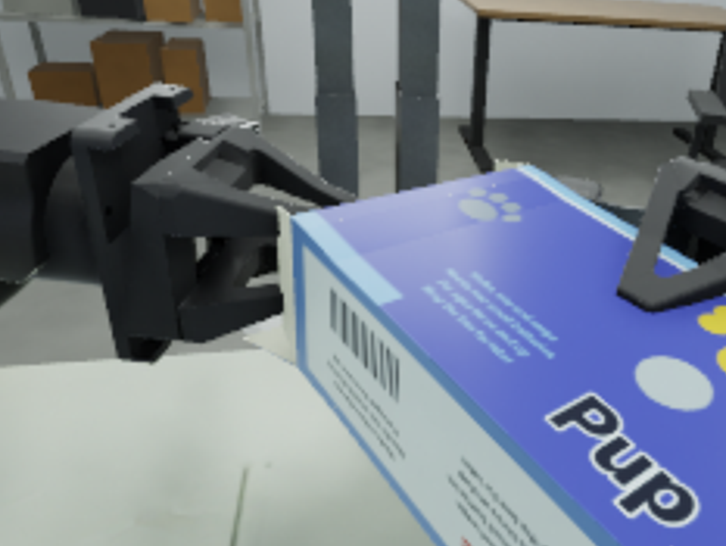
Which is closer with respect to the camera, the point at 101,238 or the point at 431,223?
the point at 431,223

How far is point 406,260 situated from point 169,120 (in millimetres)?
136

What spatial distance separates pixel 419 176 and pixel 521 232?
1.845 feet

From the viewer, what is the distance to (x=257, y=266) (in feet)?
1.032

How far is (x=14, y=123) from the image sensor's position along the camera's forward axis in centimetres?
28.5

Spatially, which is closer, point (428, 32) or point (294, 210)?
point (294, 210)

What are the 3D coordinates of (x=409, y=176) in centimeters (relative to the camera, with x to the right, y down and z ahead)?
(6.1, -11.7, 78.9)

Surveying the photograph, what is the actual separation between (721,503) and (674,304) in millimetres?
77

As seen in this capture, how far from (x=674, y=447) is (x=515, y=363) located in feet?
0.154

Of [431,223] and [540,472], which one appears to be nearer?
[540,472]

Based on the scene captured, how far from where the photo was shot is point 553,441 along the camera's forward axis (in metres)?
0.150

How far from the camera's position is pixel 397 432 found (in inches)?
8.22

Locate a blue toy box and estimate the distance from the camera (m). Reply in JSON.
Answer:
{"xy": [428, 354], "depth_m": 0.178}

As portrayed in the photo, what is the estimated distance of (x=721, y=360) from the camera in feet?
0.567

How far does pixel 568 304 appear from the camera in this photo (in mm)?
197

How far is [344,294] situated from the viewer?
0.713ft

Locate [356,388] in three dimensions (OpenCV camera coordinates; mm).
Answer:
(0, 40, 229)

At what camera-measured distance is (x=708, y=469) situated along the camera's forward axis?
0.140 meters
